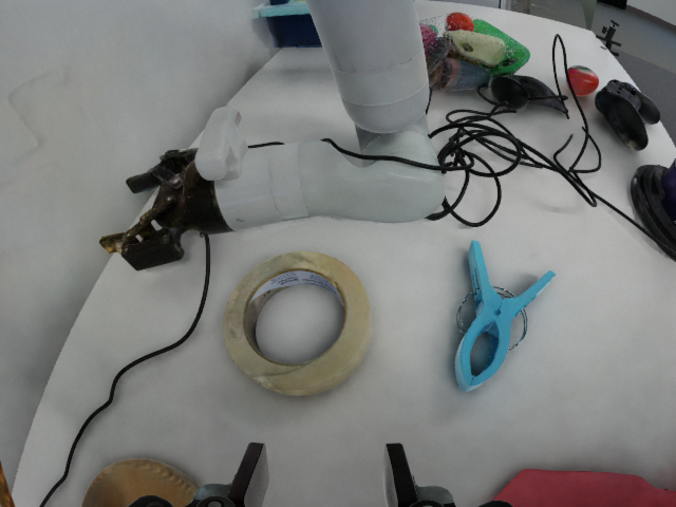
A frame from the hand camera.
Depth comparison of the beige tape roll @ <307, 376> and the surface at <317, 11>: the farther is the beige tape roll @ <307, 376>.
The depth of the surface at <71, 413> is 238 millimeters.
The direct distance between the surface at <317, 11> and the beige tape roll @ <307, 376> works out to 239 millimeters.
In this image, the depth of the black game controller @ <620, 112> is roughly 325 millimeters.
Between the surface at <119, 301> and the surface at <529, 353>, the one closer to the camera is the surface at <529, 353>.
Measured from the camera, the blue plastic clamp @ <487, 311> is 231 millimeters away.
